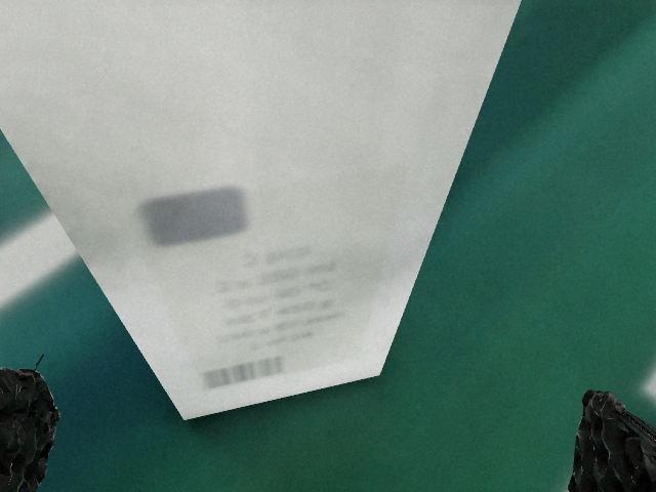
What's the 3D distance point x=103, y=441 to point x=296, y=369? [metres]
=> Around 0.088 metres.
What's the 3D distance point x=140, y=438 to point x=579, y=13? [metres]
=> Around 0.377 metres.
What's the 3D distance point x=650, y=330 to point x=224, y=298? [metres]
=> Around 0.217 metres.
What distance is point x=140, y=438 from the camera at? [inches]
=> 9.5 inches or so.
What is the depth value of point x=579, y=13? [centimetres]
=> About 39.5 centimetres.
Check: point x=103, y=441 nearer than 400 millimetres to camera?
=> yes
